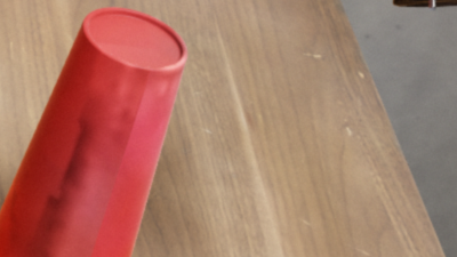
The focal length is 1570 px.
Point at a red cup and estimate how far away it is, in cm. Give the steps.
Position in the image: (121, 129)
Edge pixels: (31, 140), (154, 173)
Span in pixels = sqrt((154 - 31)^2 + (173 - 140)^2) = 127 px
True span ≈ 6.1 cm
Distance = focal length * true span / span in pixels = 1570 * 6.1 / 127 = 75.4 cm
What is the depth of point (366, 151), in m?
0.983
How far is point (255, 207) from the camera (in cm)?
89.6
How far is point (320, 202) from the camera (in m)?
0.921
